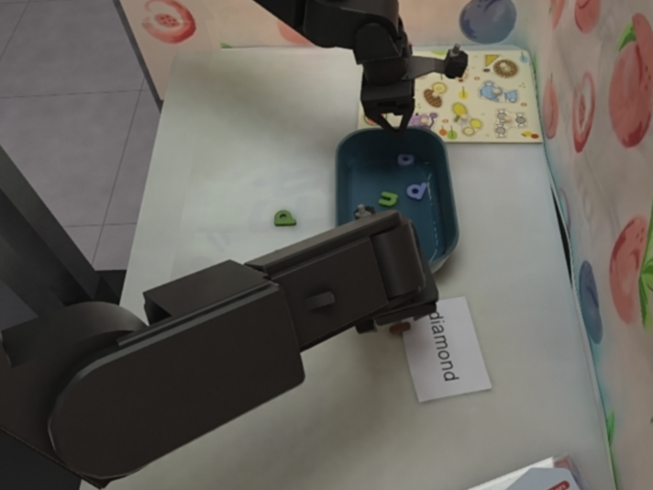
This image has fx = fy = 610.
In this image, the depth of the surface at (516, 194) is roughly 88.3 centimetres.
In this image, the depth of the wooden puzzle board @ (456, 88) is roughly 100.9 centimetres.
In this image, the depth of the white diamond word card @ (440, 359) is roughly 75.2 centimetres.
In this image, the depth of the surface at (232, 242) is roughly 88.0 centimetres.
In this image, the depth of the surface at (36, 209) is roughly 84.6 centimetres.
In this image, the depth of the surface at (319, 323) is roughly 49.0 centimetres.
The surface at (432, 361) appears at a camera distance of 75.1 centimetres.
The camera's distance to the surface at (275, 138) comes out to 98.8 centimetres.
